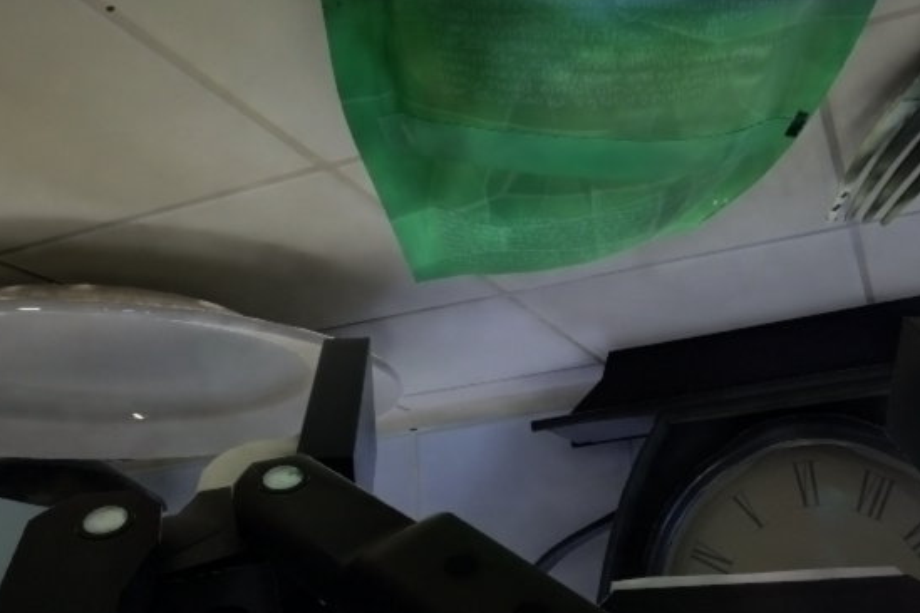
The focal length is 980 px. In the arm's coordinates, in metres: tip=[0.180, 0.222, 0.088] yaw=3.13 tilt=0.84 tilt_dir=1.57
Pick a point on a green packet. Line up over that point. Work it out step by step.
Green packet: pixel (488, 46)
Spot straight below the gripper: (606, 200)
Error right in the picture ~ -0.022 m
Error up in the picture ~ 0.028 m
Picture right, in the arm's axes = (cos(yaw), sin(yaw)) = (cos(3.13), sin(3.13)) = (-1.000, 0.012)
Picture up, in the arm's axes = (-sin(yaw), cos(yaw)) = (-0.012, -1.000)
Move = error right * picture right + error up * picture up = -0.022 * (-1.000, 0.012) + 0.028 * (-0.012, -1.000) = (0.022, -0.028) m
Target = tip + move = (0.180, 0.222) + (0.022, -0.028) = (0.202, 0.194) m
Length of the move = sqrt(0.022**2 + (-0.028)**2) = 0.036 m
Lined up before the move (within 0.02 m)? 0.036 >= 0.02, so no
